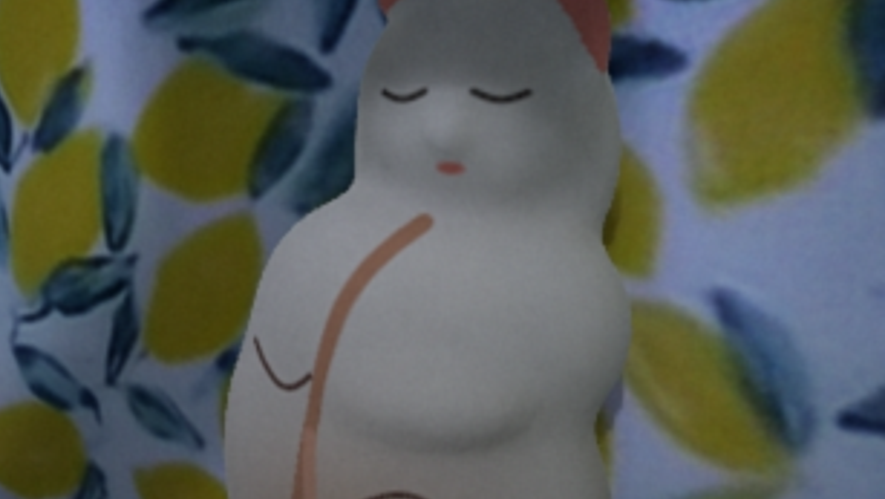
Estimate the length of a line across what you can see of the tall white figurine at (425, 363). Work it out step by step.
Physical size ≈ 8.2 cm
Edge pixels: (239, 359), (622, 368)
Apparent size = √((622 - 239)² + (368 - 359)²) = 383 px
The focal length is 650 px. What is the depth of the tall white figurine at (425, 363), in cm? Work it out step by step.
Distance = focal length · physical size / apparent size = 650 · 8.2 / 383 = 13.9 cm
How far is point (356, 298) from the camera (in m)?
0.127
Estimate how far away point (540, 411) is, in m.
0.125
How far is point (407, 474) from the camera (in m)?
0.126
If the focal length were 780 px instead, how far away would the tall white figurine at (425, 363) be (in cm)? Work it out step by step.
Distance = focal length · physical size / apparent size = 780 · 8.2 / 383 = 16.7 cm
